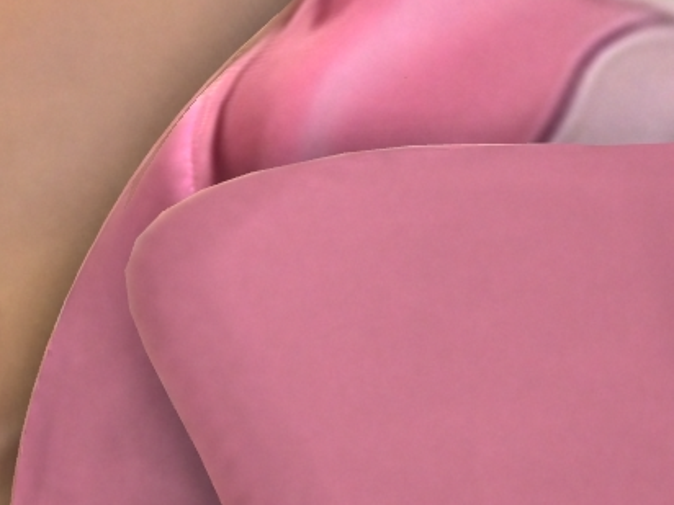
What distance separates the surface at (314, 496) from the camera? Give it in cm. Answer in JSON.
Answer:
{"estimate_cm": 14.7}
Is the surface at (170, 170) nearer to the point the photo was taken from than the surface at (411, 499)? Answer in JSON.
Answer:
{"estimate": false}
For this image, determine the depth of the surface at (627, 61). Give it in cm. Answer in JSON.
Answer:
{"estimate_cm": 17.9}
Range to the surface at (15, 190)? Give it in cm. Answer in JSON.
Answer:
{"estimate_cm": 20.4}
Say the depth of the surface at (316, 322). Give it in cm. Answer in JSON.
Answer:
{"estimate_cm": 14.8}
